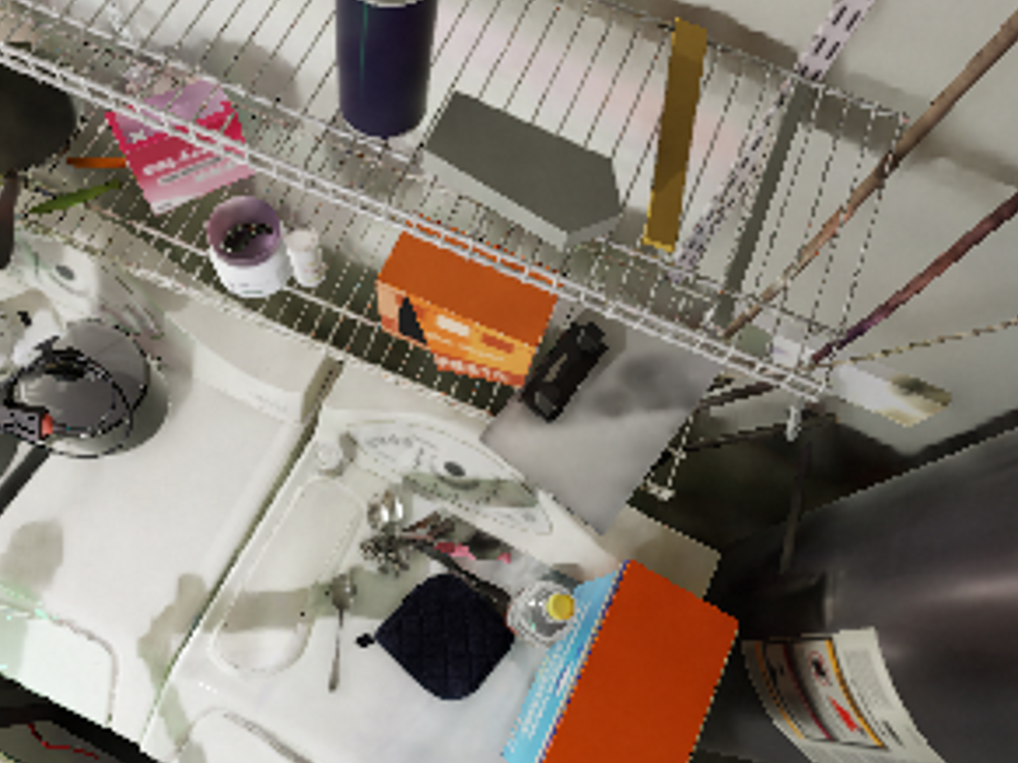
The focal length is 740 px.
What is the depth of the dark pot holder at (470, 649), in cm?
115.3
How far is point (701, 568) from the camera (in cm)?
117.6
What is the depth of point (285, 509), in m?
1.214
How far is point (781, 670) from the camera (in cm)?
112.9
